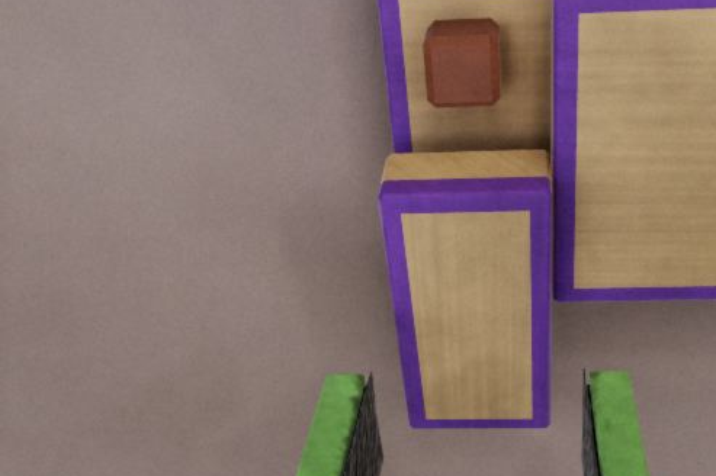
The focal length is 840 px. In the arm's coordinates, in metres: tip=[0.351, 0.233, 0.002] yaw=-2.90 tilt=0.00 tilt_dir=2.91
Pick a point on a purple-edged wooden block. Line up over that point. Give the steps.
Purple-edged wooden block: pixel (497, 288)
Where the gripper would land: (481, 340)
Offset right in the image: about 0.003 m
Offset up in the image: about 0.014 m
Image right, in the arm's axes = (cos(yaw), sin(yaw)) = (cos(-2.90), sin(-2.90)) = (-0.971, -0.239)
Image up, in the arm's axes = (-sin(yaw), cos(yaw)) = (0.239, -0.971)
Move = offset right * image right + offset up * image up = 0.003 * (-0.971, -0.239) + 0.014 * (0.239, -0.971) = (0.000, -0.014) m
Goal = tip + move = (0.351, 0.233) + (0.000, -0.014) = (0.351, 0.219) m
Length of the move = sqrt(0.000^2 + (-0.014)^2) = 0.014 m
Lined up to begin with (within 0.02 m)? 0.014 < 0.02, so yes
